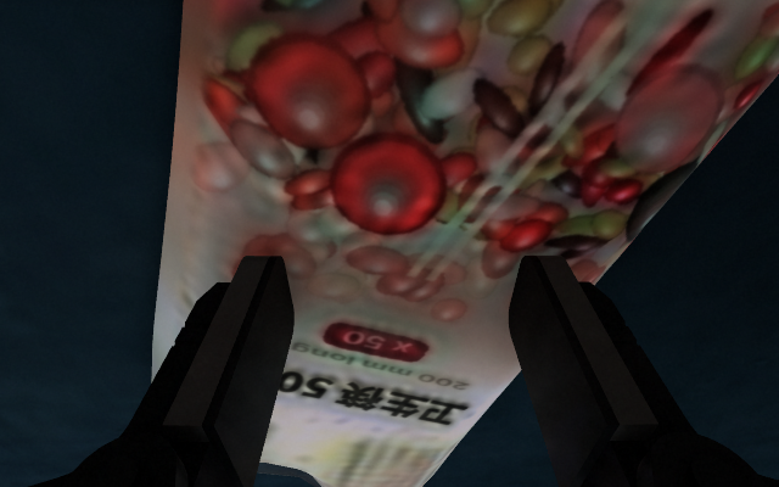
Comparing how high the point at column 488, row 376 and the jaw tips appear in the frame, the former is lower.
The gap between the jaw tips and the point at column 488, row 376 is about 4.3 cm.
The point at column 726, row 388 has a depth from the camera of 16.0 cm.
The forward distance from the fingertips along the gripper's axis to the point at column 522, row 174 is 0.6 cm.
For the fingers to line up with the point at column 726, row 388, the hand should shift 12.9 cm to the right.
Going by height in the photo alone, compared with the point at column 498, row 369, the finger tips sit higher.
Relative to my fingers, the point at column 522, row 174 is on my right.
